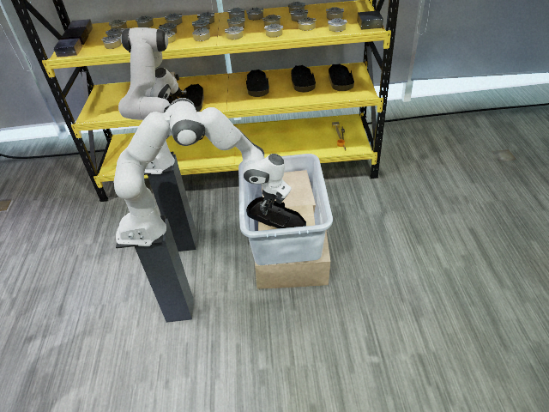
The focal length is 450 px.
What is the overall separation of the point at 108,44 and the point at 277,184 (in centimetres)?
133.4

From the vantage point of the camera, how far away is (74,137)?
2846 millimetres

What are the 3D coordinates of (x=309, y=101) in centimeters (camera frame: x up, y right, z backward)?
(63.6, 21.2, -276.1)

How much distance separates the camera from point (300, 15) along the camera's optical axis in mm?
2601

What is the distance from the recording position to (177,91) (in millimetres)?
2641

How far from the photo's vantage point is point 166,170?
2353mm

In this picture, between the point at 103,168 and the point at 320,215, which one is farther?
the point at 103,168

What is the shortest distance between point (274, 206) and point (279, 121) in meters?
1.204

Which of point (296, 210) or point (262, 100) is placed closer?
point (296, 210)

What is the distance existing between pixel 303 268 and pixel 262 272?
0.735 ft

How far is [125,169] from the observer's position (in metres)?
1.752

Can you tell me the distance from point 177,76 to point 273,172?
1.107 m

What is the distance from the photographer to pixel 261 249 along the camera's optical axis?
2285mm

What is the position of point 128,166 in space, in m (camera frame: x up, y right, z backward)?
(0.156, -0.572, -1.769)

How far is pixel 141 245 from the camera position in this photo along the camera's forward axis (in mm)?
2011

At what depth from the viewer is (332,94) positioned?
280.2 centimetres
